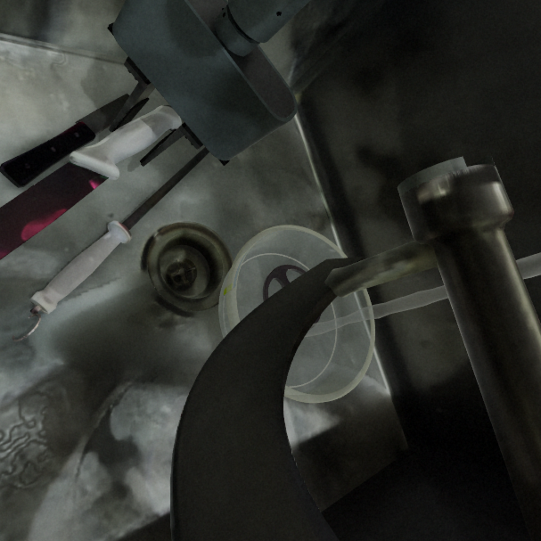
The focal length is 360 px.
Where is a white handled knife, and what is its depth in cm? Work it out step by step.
Position in the image: (35, 213)
Edge pixels: (31, 186), (54, 220)
Size in the image = √((54 - 31)² + (220 - 186)²) = 41 px
True size ≈ 3.9 cm
Distance = focal length · true size / size in the image = 360 · 3.9 / 41 = 34.2 cm
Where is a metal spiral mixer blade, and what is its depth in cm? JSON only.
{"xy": [221, 468], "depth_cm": 12.1}
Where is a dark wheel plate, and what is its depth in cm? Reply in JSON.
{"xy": [276, 272], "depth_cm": 52.4}
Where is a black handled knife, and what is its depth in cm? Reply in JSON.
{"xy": [82, 136], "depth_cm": 43.8}
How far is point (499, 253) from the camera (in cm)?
16.3
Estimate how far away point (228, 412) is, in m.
0.15
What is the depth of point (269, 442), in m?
0.13
